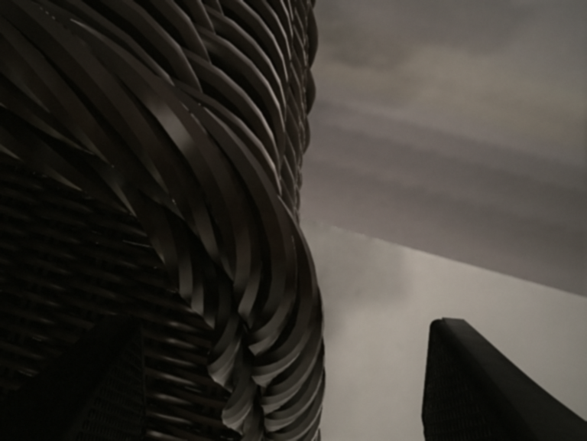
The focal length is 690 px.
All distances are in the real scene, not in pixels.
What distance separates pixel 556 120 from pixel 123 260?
166mm

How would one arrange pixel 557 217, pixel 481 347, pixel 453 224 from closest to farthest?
pixel 481 347 → pixel 557 217 → pixel 453 224

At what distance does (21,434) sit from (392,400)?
161 mm

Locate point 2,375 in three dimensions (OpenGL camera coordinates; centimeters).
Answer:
(-9.3, -5.0, -22.0)

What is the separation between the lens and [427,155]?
0.352 metres

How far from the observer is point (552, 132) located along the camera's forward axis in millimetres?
271

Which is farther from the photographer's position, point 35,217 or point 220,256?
point 35,217

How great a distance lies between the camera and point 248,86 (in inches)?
3.34

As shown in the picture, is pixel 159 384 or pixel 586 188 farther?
pixel 586 188

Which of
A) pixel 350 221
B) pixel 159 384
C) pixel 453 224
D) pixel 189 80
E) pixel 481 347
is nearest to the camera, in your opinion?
pixel 189 80

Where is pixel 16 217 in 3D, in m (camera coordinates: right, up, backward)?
(-0.097, 0.001, -0.240)

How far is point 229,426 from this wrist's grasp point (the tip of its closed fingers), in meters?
0.016

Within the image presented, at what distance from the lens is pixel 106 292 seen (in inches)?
8.82

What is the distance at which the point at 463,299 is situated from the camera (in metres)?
0.226

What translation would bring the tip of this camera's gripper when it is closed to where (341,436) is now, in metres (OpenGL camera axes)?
(0.017, -0.045, -0.100)

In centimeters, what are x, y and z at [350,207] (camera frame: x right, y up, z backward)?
(4.6, 1.1, -55.7)

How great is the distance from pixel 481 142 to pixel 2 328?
0.210 metres

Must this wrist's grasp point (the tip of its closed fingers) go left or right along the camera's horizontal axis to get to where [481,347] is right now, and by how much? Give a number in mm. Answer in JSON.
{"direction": "right", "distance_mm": 30}

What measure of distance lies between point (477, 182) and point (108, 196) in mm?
332

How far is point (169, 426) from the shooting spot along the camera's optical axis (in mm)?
215

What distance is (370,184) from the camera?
456 millimetres

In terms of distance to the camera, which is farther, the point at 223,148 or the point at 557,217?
the point at 557,217

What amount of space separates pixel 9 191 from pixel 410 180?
0.803 feet

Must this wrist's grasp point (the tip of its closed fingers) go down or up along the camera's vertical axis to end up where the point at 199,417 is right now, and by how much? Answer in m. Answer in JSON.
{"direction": "down", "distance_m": 0.035}

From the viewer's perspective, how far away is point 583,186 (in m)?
0.325

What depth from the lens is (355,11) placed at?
222 mm
